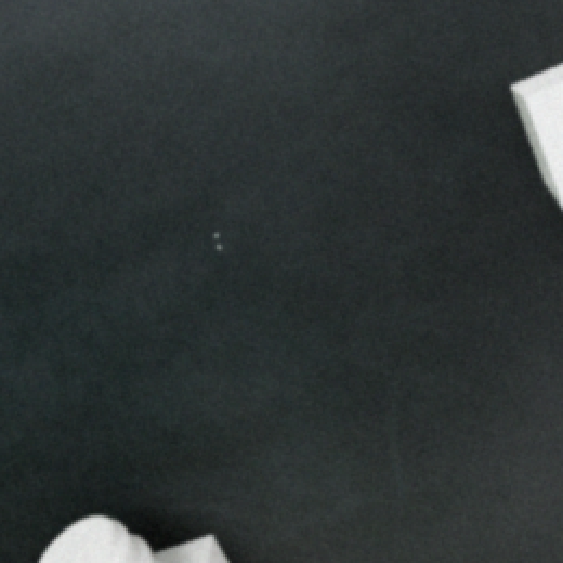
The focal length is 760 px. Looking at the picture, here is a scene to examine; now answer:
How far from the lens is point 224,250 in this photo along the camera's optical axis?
166 millimetres

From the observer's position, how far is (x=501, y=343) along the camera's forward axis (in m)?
0.159

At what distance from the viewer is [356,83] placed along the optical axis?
0.150 meters

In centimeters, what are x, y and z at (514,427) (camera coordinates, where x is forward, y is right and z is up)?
(16.5, 5.3, -3.3)

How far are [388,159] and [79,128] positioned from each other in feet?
0.211

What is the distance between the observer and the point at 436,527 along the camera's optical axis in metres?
0.177

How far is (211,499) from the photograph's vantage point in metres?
0.187

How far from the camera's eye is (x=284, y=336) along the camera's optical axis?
169 mm

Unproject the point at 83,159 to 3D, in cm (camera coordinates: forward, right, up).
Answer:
(16.6, -4.0, 2.5)

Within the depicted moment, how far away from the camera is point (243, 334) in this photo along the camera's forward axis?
17.1 cm

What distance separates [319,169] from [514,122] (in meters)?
0.040

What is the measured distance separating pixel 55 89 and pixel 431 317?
9.1 cm

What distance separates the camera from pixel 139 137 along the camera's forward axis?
0.533 ft

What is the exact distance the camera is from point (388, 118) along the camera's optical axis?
150mm

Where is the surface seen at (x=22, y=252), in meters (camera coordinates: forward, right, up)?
(0.176, -0.056, 0.006)
